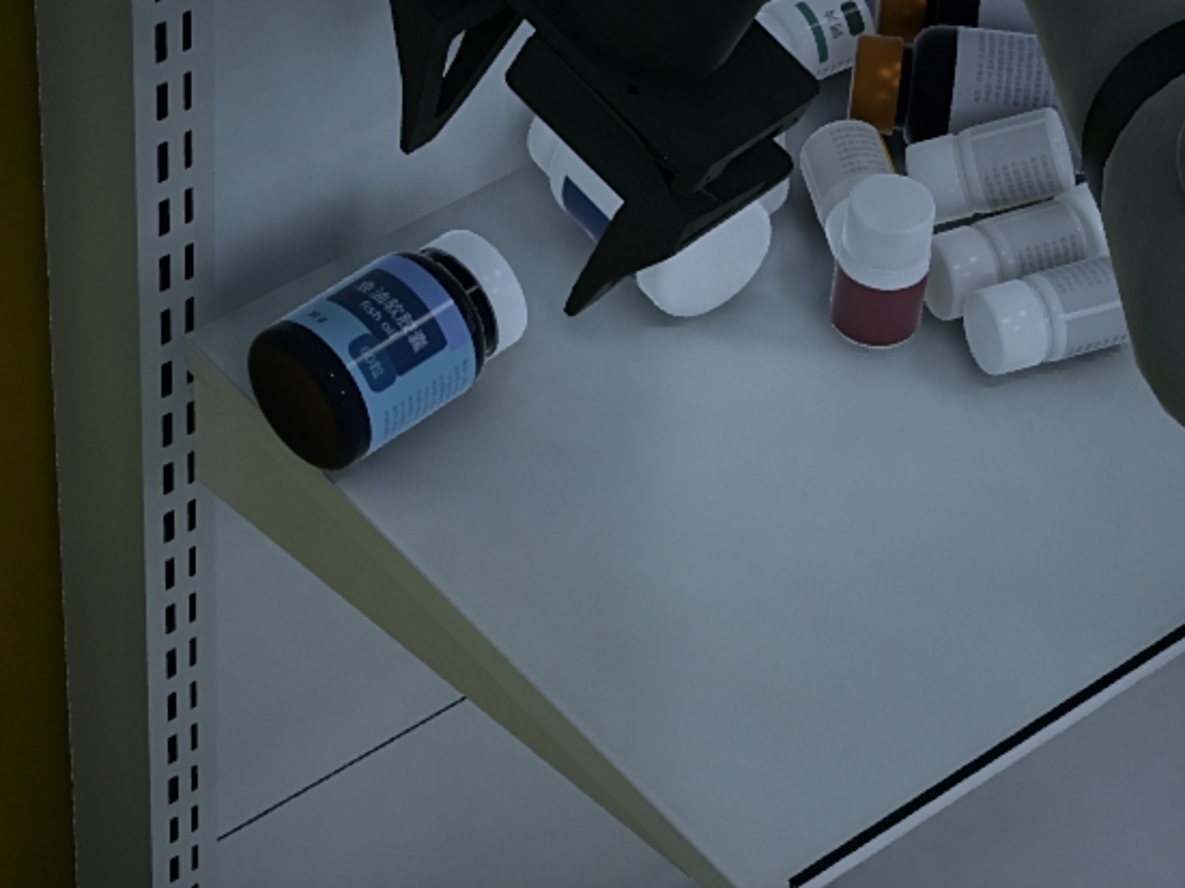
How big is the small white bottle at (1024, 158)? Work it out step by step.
Real size ≈ 4.1 cm
Endpoints: (957, 175), (1068, 147)
Apparent size = √((1068 - 957)² + (175 - 147)²) = 114 px
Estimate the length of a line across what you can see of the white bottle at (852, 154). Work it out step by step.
Real size ≈ 3.2 cm
Endpoints: (808, 189), (879, 134)
Apparent size = √((879 - 808)² + (189 - 134)²) = 90 px
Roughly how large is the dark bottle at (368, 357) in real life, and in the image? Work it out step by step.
Real size ≈ 8.1 cm
Endpoints: (269, 422), (479, 286)
Apparent size = √((479 - 269)² + (422 - 286)²) = 250 px
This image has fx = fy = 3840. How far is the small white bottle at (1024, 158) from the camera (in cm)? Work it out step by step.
Depth = focal length · real size / apparent size = 3840 · 4.1 / 114 = 138.1 cm
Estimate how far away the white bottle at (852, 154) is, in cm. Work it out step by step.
Depth = focal length · real size / apparent size = 3840 · 3.2 / 90 = 136.5 cm
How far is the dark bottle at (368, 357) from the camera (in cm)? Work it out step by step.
Depth = focal length · real size / apparent size = 3840 · 8.1 / 250 = 124.4 cm
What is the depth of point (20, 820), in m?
1.532
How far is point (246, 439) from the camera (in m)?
1.283
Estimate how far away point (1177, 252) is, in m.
0.794
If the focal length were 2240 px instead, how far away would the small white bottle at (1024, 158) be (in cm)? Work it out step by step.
Depth = focal length · real size / apparent size = 2240 · 4.1 / 114 = 80.6 cm
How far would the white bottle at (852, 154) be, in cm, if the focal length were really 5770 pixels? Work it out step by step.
Depth = focal length · real size / apparent size = 5770 · 3.2 / 90 = 205.2 cm
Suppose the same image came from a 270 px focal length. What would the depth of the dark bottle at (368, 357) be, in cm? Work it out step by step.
Depth = focal length · real size / apparent size = 270 · 8.1 / 250 = 8.7 cm
